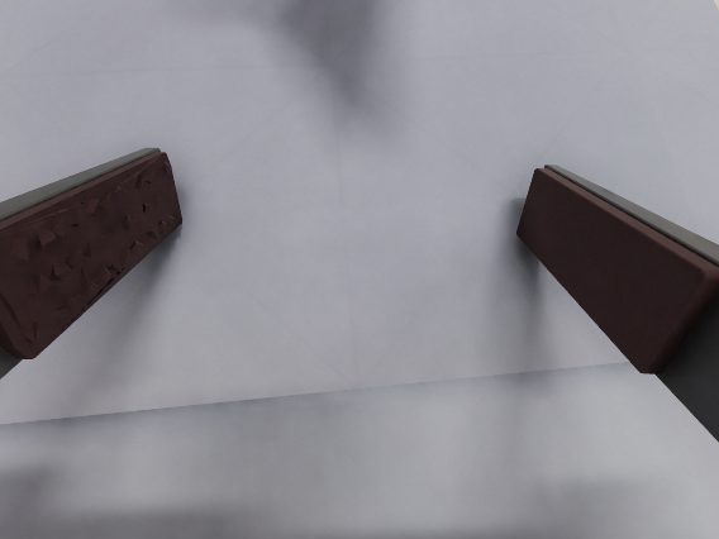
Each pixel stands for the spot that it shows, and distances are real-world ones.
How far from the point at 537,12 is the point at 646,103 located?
50 mm

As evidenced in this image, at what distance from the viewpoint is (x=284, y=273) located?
3.78 inches

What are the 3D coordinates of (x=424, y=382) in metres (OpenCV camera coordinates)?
(0.017, 0.029, 0.090)

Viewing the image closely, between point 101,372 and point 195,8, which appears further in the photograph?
point 195,8

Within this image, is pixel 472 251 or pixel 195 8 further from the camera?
pixel 195 8

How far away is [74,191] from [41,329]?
0.02 m

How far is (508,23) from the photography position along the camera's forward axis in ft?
0.41

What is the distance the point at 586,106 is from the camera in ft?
0.38

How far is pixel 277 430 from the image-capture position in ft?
0.28

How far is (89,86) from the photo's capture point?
0.369 ft

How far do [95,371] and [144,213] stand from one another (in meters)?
0.04

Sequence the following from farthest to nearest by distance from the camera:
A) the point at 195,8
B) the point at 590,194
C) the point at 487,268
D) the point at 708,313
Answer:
the point at 195,8
the point at 487,268
the point at 590,194
the point at 708,313

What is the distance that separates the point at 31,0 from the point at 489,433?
0.20 metres

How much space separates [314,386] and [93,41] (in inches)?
5.20

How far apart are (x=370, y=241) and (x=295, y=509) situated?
6.9 cm

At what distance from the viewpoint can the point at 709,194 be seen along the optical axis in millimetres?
106

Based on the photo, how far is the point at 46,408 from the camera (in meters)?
0.08

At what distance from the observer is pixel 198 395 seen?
0.279ft

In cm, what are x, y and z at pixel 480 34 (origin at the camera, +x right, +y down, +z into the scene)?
(4.2, -8.2, 12.3)

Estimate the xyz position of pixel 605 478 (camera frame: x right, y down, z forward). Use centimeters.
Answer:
(6.0, 5.1, 8.4)

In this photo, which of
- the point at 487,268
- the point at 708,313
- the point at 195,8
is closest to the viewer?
the point at 708,313

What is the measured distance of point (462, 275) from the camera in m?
0.10

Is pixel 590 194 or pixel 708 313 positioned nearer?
pixel 708 313
